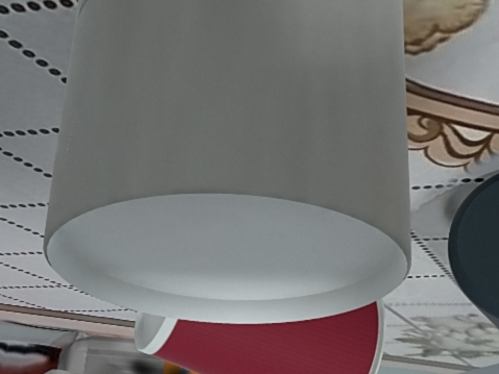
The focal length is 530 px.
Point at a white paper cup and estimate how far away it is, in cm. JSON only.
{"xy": [273, 60], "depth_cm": 6.3}
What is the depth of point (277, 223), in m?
0.072
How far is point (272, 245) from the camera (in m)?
0.078
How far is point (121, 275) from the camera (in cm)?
9.1
